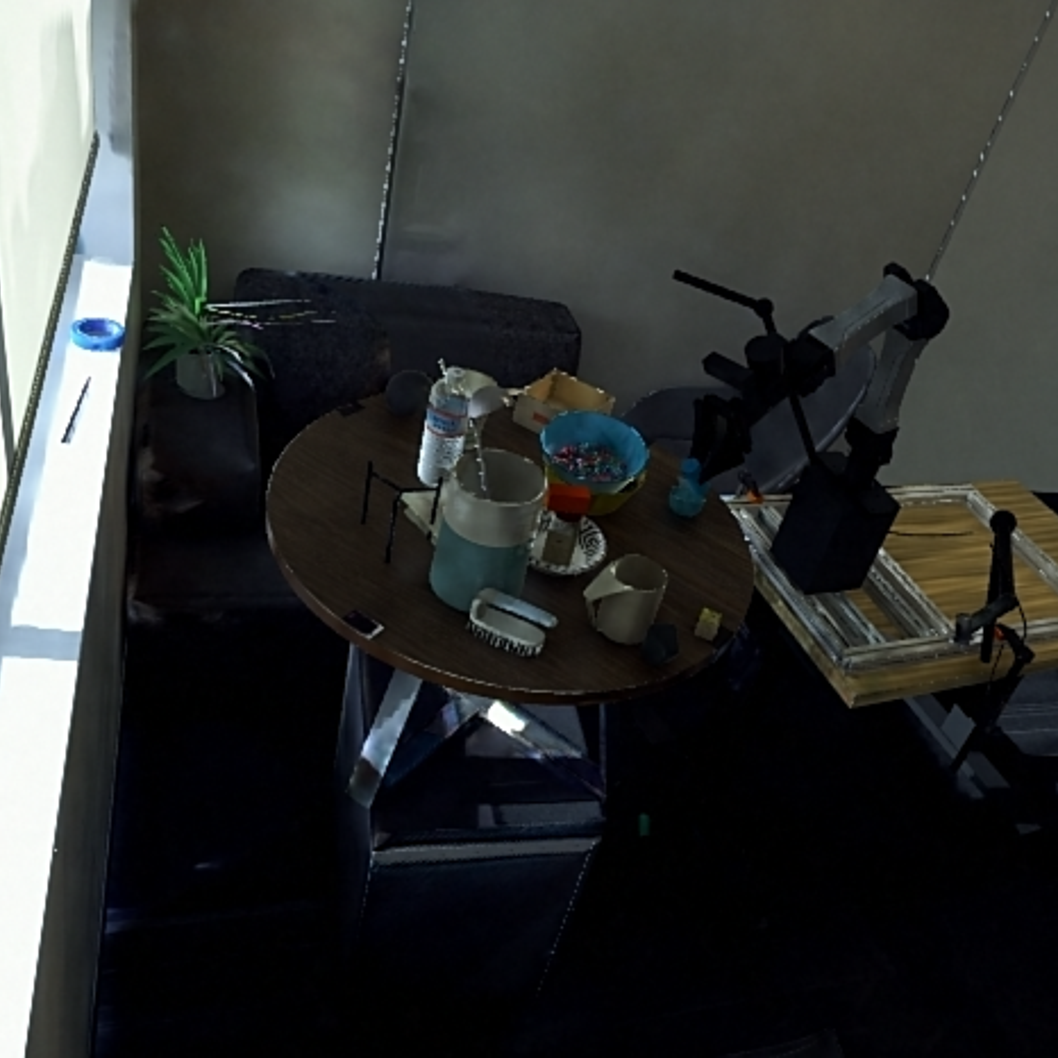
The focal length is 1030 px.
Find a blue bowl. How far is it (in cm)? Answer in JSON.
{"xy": [566, 432], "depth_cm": 171.8}
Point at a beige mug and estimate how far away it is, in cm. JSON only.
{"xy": [625, 580], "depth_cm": 146.7}
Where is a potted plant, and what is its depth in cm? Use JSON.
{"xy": [205, 346], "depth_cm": 241.2}
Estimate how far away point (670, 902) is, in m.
2.334
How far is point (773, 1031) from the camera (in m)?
2.147
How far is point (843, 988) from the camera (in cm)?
227.1
